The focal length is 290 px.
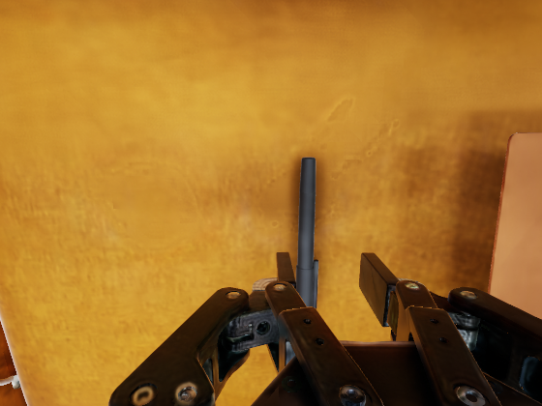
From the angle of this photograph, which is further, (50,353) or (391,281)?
(50,353)

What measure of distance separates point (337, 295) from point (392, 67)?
17.9cm

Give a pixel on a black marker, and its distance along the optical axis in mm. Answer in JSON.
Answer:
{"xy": [308, 218], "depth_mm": 217}

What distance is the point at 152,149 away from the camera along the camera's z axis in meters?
0.215

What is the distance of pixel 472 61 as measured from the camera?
0.206m

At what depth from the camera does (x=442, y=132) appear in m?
0.216

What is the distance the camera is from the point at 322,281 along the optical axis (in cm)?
24.6

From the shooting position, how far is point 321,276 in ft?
0.802

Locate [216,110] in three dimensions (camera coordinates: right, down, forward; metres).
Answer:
(-0.039, -0.066, 0.211)

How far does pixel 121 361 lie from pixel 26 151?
19.4cm

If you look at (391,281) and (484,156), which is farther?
(484,156)

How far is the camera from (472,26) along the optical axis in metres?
0.203

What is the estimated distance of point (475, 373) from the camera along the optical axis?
0.230 ft

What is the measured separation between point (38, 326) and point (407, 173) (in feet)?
1.110

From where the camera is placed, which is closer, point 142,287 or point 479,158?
point 479,158

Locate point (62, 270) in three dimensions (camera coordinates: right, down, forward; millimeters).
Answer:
(-173, 56, 240)

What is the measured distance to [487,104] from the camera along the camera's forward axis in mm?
212

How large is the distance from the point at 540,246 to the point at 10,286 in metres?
0.394
